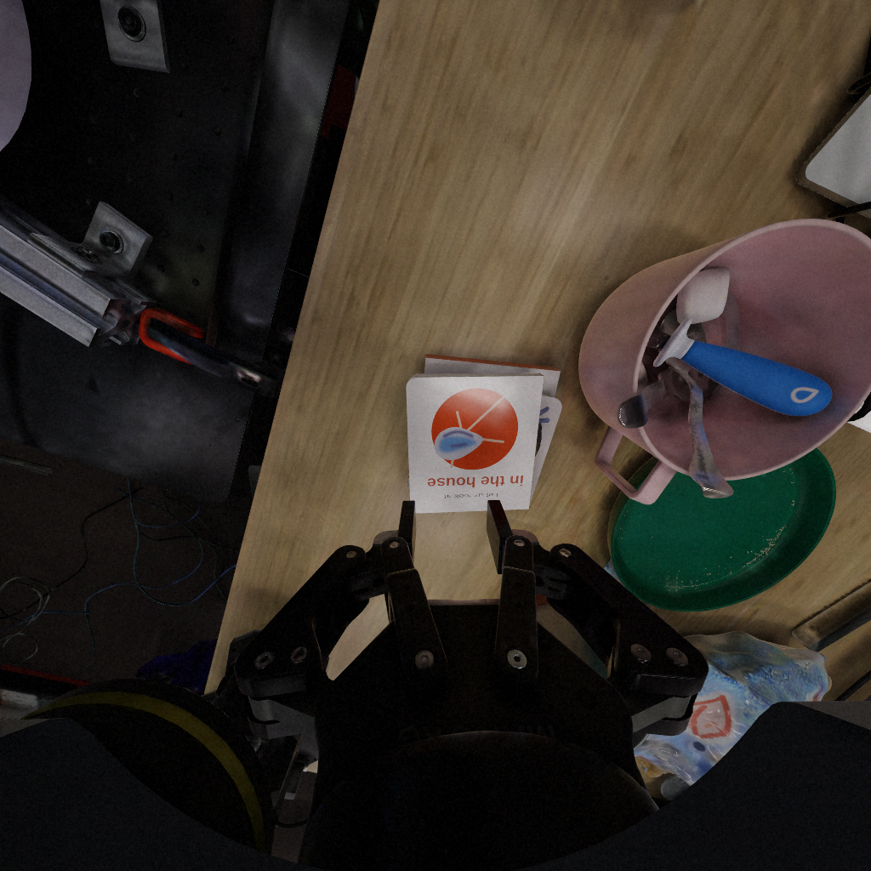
Prompt: What translation, sideways and vertical only, points the jaws at the point at column 634, row 591? Roughly is fine.
Response: Adjust 18 cm right and 13 cm down.

Prompt: In the wrist view, how should the gripper be shifted to sit in line with the point at column 195, row 281? Roughly is fine.
Response: Move 20 cm left and 14 cm up.

Prompt: If the end effector should aim straight at the point at column 830, row 326, what in-plane move is needed? Roughly is fine.
Response: I'd say 21 cm right and 11 cm up.

Prompt: How far in front of the end effector tip, along its axis, is the point at column 830, row 326? Roughly is fine.
Response: Looks like 2 cm.

Prompt: Along the gripper's pointing direction, would the point at column 195, row 281 lie beyond a 5 cm advance? Return a boolean.
Response: true

